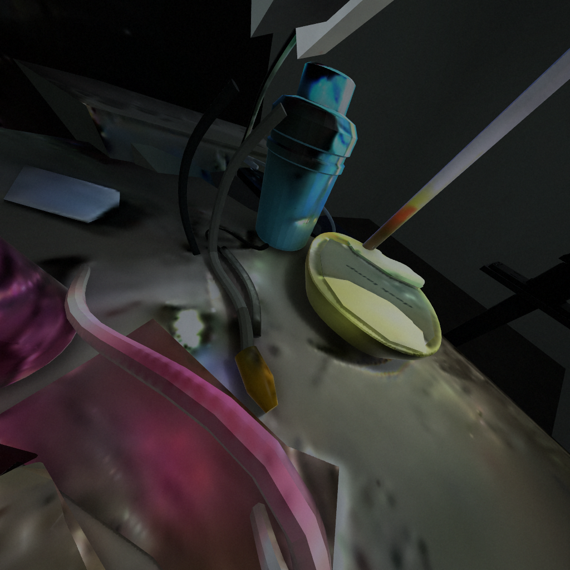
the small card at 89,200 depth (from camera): 19.3 cm
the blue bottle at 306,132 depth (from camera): 14.6 cm
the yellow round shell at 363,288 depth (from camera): 17.0 cm
